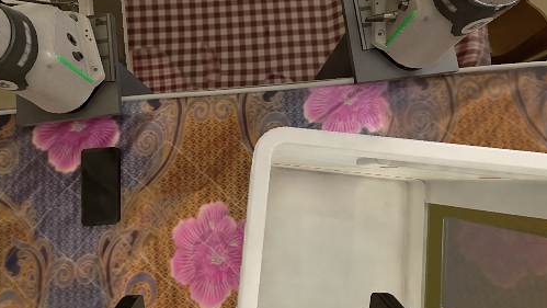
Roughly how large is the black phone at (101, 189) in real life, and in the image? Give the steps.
Physical span: about 17.0 cm
Endpoints: (101, 148), (101, 225)
Span in the image = 225 - 148 = 77 px
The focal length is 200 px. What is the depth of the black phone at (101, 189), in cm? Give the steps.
Distance = focal length * physical span / span in the image = 200 * 17.0 / 77 = 44.2 cm
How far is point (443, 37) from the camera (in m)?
0.36
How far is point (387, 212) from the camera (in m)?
0.44
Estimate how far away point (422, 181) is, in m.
0.40
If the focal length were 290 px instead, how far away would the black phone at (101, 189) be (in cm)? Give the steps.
Distance = focal length * physical span / span in the image = 290 * 17.0 / 77 = 64.0 cm
